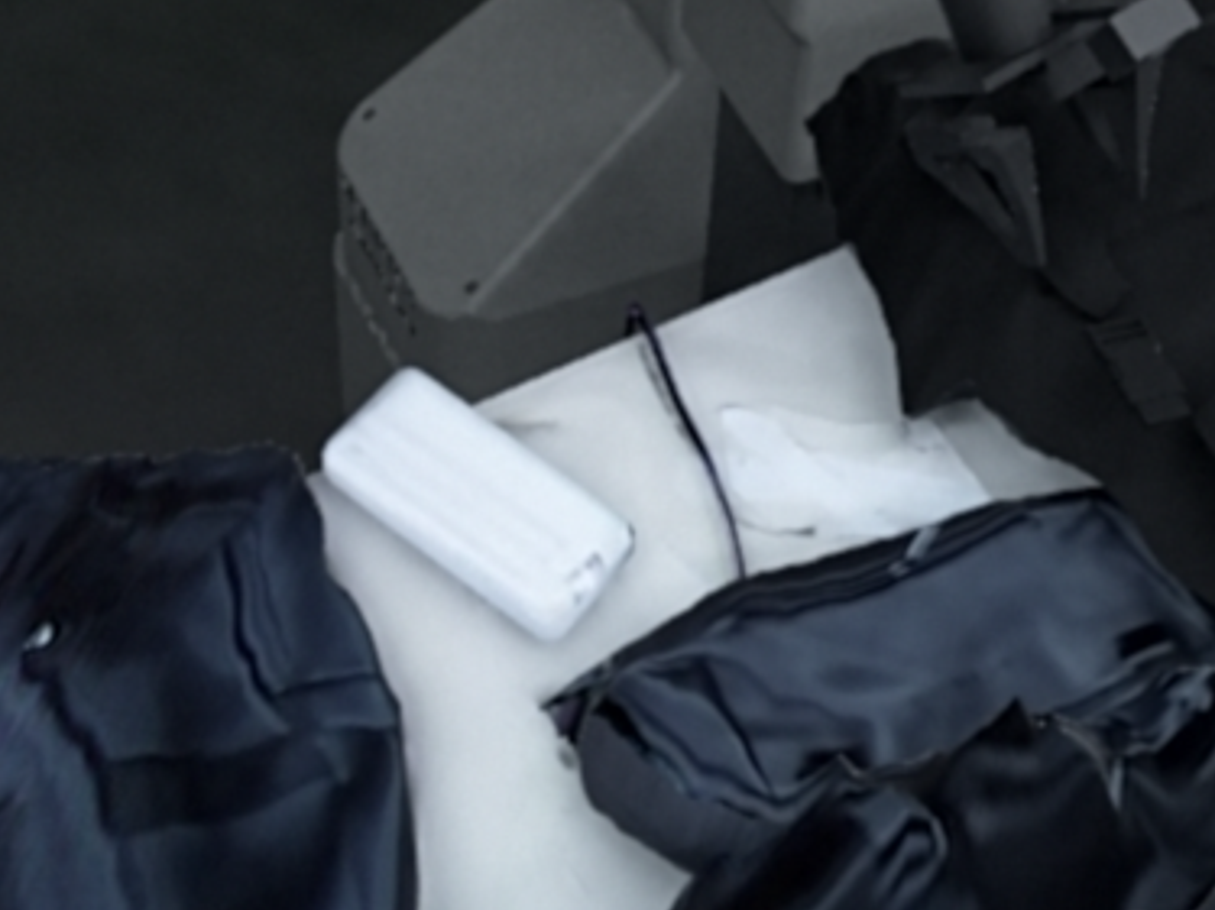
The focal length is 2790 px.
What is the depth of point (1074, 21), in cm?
128.1
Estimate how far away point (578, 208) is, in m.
1.93
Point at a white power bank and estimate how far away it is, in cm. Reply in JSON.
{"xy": [523, 552], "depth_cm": 131.9}
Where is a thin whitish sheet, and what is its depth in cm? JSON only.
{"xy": [798, 480], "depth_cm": 139.3}
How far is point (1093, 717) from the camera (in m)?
1.28
